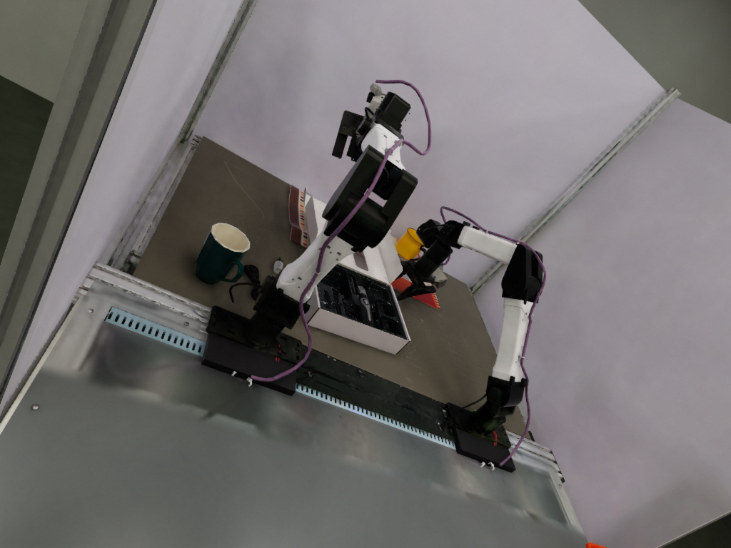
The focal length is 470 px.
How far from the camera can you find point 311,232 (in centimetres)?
124.6

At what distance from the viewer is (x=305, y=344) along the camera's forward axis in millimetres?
1033

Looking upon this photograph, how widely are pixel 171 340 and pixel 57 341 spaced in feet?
0.566

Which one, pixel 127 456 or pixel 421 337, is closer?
pixel 127 456

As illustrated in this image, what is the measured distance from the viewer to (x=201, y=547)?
2.025ft

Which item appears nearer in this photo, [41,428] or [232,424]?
[41,428]

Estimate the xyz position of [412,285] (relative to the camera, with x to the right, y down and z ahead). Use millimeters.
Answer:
(134, 31, 1341)

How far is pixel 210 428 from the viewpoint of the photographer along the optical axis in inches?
29.44

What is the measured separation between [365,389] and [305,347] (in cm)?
16.0

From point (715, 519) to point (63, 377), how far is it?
1.266 meters

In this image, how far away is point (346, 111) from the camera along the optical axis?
104.8 cm

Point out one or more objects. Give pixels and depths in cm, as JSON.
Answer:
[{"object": "dark green mug", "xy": [220, 248], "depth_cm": 92.1}]

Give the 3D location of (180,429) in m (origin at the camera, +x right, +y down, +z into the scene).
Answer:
(-0.279, 0.235, 0.717)

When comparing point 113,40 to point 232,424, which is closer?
point 113,40

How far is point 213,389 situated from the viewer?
0.804 metres

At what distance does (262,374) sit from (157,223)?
1.462 feet

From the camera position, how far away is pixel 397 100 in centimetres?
92.1

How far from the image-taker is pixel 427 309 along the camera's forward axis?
1520mm
